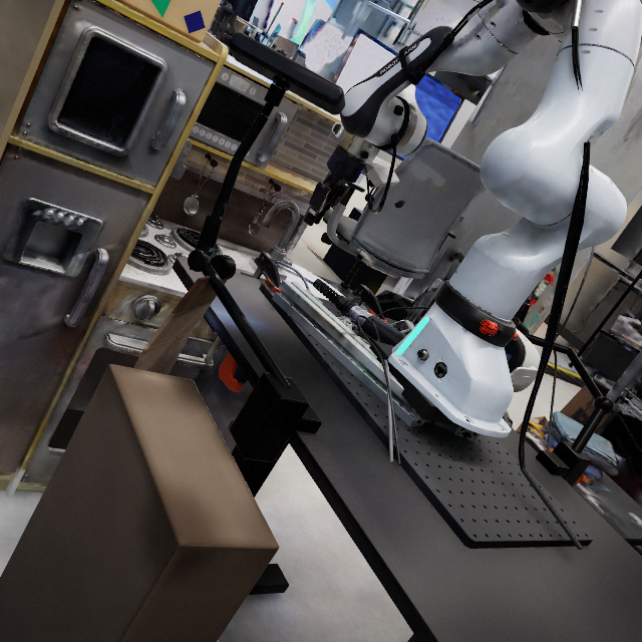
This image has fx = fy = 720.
Query: For this image, determine the depth of the appliance door at [93, 63].
Result: 3.7 ft
Query: Is the tall carton at [113, 555] nearer to the point the photo was taken from than the tap spout at [284, 240]?
Result: yes
Query: the depth at the surface at [94, 93]?
Result: 3.8 ft
